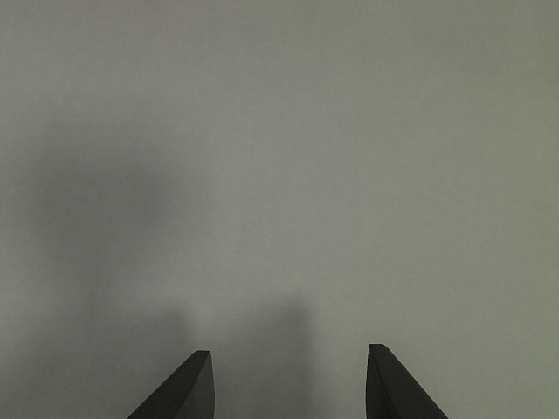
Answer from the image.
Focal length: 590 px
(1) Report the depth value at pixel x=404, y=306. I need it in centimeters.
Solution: 16.1
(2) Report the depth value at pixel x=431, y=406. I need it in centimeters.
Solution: 8.3
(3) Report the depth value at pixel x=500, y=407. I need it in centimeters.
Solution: 15.5
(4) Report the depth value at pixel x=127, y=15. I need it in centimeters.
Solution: 17.9
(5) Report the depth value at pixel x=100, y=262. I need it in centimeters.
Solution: 16.8
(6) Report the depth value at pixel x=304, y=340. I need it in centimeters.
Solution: 16.1
